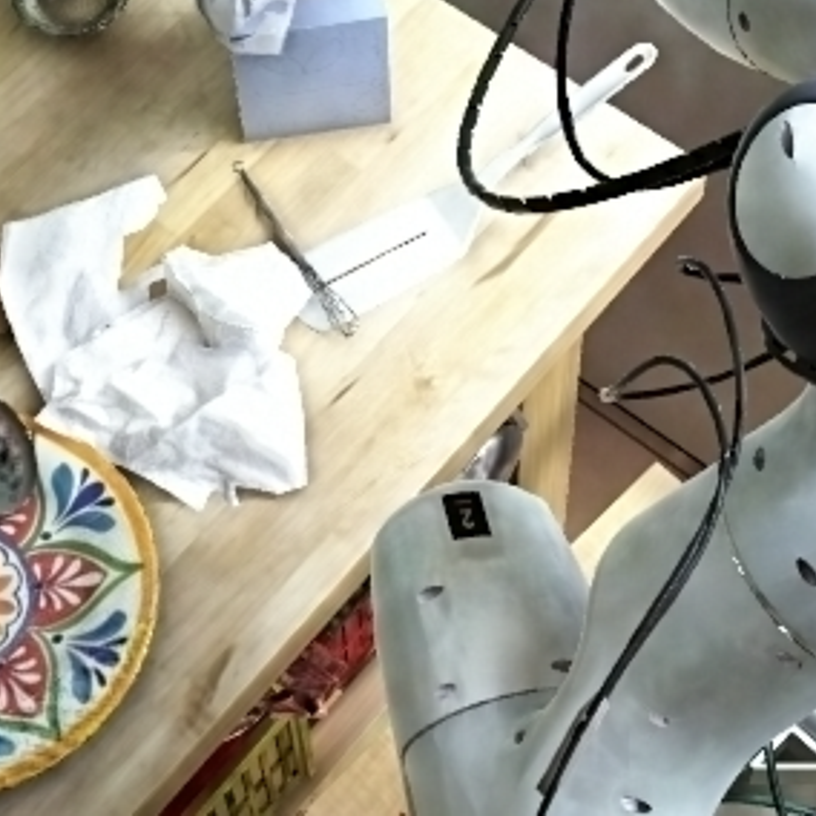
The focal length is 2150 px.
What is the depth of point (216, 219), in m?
1.562
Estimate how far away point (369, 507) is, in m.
1.432
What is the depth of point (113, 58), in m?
1.646
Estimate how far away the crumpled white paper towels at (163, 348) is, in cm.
149.1
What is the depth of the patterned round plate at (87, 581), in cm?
141.3
